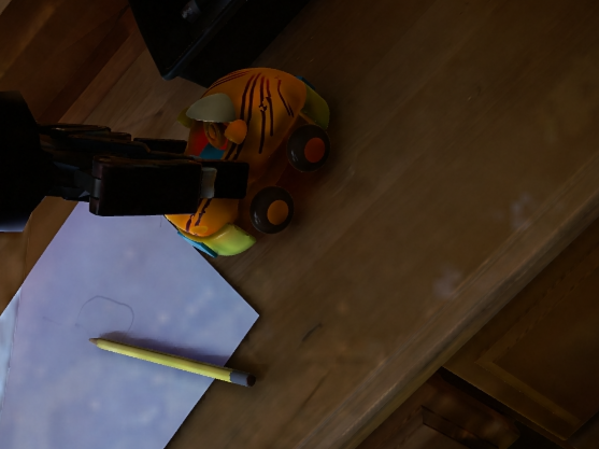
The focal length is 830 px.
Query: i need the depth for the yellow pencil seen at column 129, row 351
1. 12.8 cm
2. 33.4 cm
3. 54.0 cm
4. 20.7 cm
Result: 3. 54.0 cm
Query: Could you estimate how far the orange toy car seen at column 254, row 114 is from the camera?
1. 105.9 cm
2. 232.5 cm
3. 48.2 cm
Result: 3. 48.2 cm
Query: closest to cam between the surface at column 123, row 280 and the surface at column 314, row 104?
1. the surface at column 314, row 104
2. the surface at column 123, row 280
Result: 1. the surface at column 314, row 104
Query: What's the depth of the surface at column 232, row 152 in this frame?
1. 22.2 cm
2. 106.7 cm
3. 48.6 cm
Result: 3. 48.6 cm
